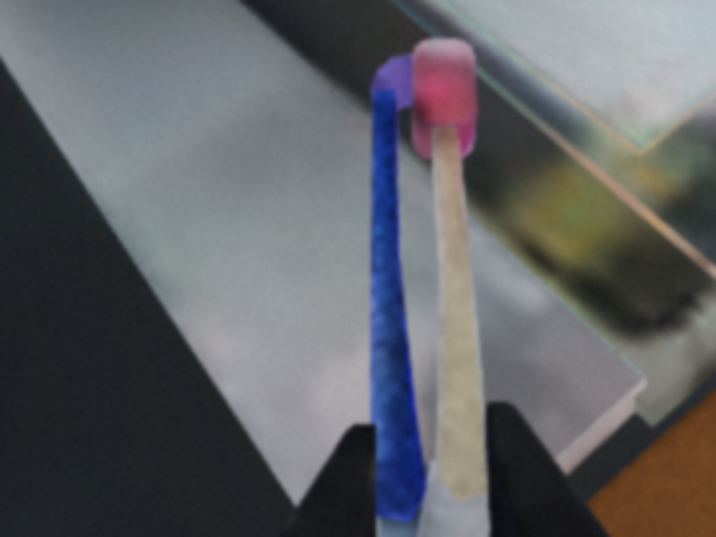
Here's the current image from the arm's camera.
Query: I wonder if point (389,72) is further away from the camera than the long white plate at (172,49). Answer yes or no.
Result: No
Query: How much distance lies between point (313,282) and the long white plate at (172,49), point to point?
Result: Looks like 11 centimetres.
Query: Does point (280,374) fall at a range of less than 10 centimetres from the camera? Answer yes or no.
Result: No
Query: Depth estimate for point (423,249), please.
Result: Maybe 25 centimetres.
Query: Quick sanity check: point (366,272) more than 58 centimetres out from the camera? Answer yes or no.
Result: No
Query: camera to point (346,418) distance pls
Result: That's 23 centimetres.
